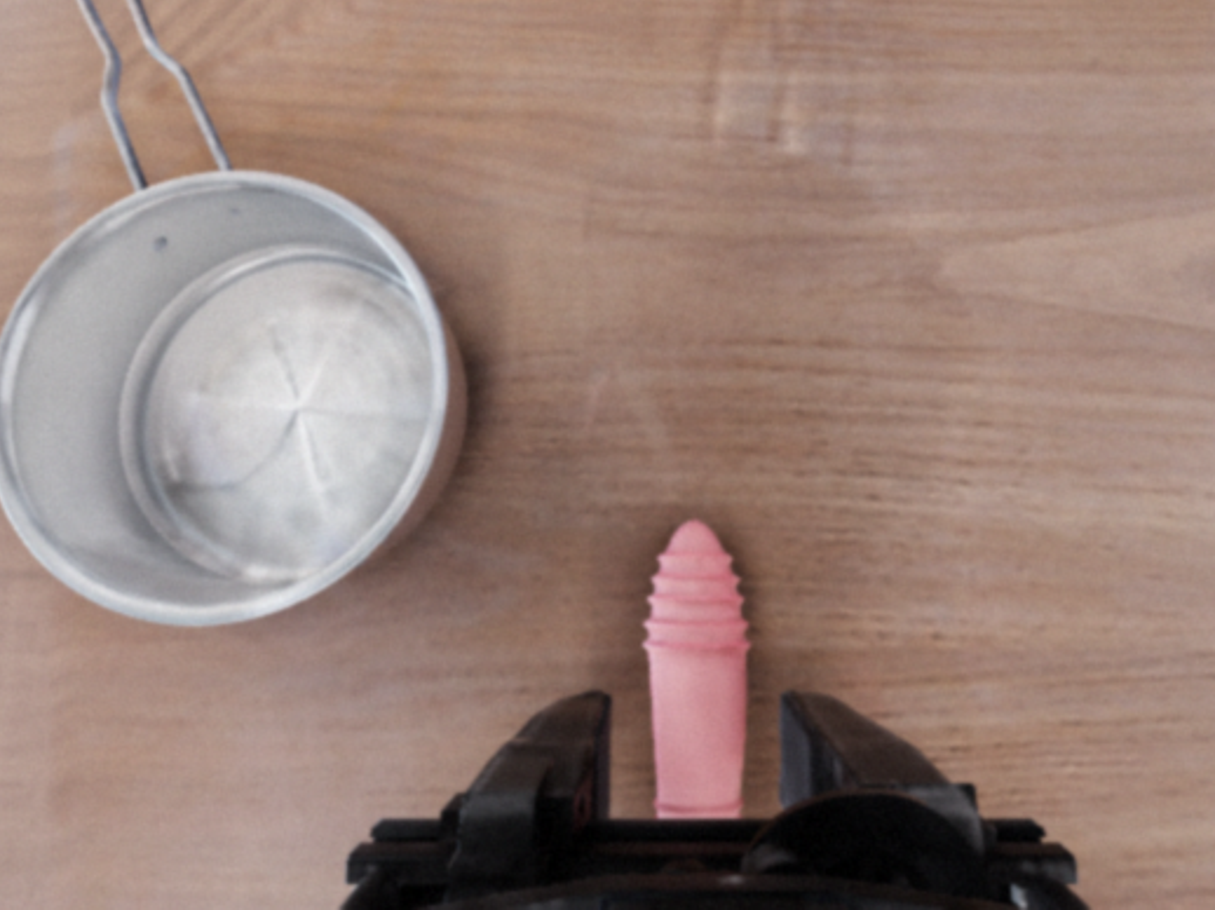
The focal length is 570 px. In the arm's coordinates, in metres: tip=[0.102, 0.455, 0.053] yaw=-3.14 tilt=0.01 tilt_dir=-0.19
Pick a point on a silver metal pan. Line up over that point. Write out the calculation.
Silver metal pan: pixel (200, 404)
Going straight down, the gripper lands at: (693, 732)
Offset right in the image ≈ -0.129 m
Offset up in the image ≈ 0.079 m
Image right, in the arm's axes = (cos(yaw), sin(yaw)) = (cos(-3.14), sin(-3.14)) = (-1.000, -0.002)
Image up, in the arm's axes = (-sin(yaw), cos(yaw)) = (0.002, -1.000)
Move = offset right × image right + offset up × image up = -0.129 × (-1.000, -0.002) + 0.079 × (0.002, -1.000) = (0.129, -0.079) m
New position = tip + move = (0.102, 0.455) + (0.129, -0.079) = (0.231, 0.376) m
Length of the move = √(0.129² + (-0.079)²) = 0.151 m
Lined up before moving (within 0.02 m)? 0.151 ≥ 0.02, so no
